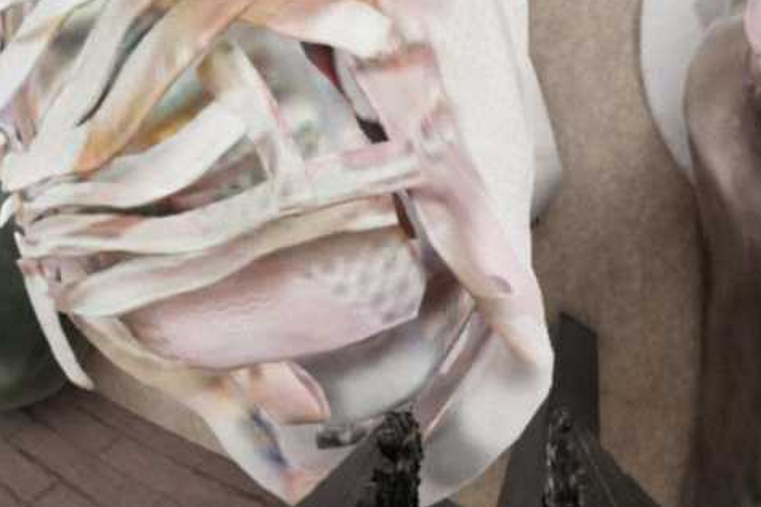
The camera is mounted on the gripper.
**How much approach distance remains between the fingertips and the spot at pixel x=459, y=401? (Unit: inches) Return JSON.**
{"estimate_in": 1.0}

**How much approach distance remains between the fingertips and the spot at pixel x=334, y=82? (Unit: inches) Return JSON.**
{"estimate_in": 0.6}

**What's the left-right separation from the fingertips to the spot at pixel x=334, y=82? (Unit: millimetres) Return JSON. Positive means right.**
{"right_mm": -24}

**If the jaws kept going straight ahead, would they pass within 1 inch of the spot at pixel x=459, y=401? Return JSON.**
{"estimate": true}

